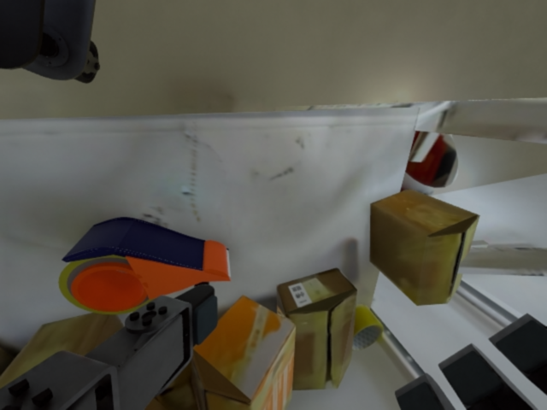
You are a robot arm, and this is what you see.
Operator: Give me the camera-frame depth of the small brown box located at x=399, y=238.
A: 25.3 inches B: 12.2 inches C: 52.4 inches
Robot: B
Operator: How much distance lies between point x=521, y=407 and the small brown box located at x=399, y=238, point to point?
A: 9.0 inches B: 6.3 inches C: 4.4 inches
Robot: A
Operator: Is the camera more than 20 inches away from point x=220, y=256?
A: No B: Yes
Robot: A
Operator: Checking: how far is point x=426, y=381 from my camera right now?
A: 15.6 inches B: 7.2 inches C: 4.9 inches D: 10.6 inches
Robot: C
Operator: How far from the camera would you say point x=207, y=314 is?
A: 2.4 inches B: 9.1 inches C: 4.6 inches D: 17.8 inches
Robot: C
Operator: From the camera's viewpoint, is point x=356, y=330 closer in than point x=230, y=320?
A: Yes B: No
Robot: B
